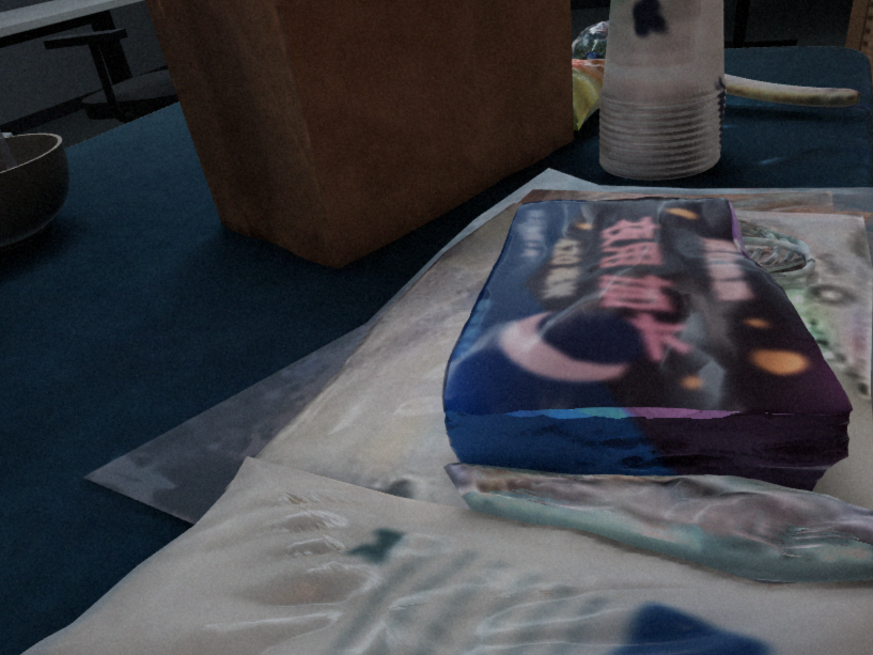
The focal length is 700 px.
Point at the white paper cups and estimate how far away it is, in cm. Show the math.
Position in the image: (672, 24)
Edge pixels: (607, 37), (723, 37)
Apparent size = 723 - 607 = 116 px
True size ~ 6.4 cm
Depth = focal length * true size / apparent size = 700 * 6.4 / 116 = 38.6 cm
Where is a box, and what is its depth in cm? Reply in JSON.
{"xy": [392, 114], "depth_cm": 38.4}
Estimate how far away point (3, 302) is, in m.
0.418
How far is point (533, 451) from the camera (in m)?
0.203
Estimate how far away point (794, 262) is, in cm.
31.3
